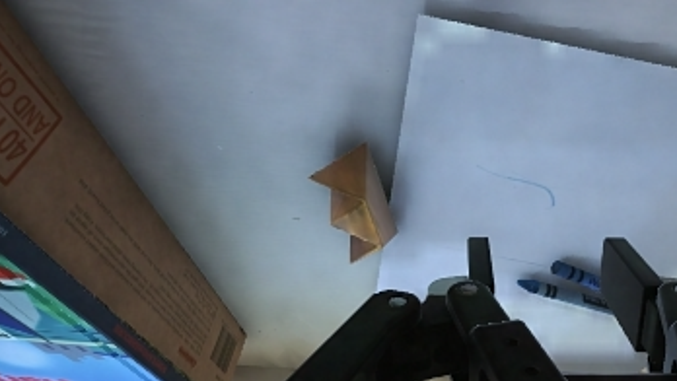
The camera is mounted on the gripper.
* **viewer distance to the spot at 117,162 (inches):** 9.5
* **the spot at 584,360/the picture book seen at 45,354 closer to camera:** picture book seen at 45,354
* **closer to camera (the spot at 465,69 vs the spot at 12,166):** spot at 465,69
* **the spot at 269,115 depth from viewpoint (inches):** 7.9
